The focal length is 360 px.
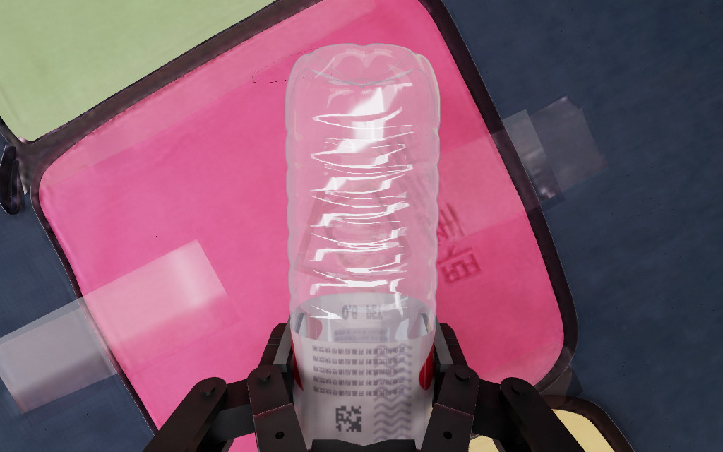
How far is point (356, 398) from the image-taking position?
0.429 feet

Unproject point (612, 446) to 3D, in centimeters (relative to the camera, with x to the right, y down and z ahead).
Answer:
(17.1, 15.0, 24.3)

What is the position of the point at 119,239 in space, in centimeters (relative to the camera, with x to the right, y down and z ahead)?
(-16.3, 0.9, 24.1)

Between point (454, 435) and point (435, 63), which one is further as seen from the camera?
point (435, 63)

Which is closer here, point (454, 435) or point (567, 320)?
point (454, 435)

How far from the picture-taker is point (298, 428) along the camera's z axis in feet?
0.342

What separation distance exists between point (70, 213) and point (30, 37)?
4.49 inches

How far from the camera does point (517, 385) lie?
124 millimetres

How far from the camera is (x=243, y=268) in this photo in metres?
0.240

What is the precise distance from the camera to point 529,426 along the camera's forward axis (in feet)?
0.363

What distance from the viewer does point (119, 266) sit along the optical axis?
243mm

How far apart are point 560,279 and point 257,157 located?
0.697 ft

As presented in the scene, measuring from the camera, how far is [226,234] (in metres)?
0.238

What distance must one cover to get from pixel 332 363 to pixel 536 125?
0.629ft

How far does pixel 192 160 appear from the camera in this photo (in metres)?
0.233

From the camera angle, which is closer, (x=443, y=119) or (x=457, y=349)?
(x=457, y=349)

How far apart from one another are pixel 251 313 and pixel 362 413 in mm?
135
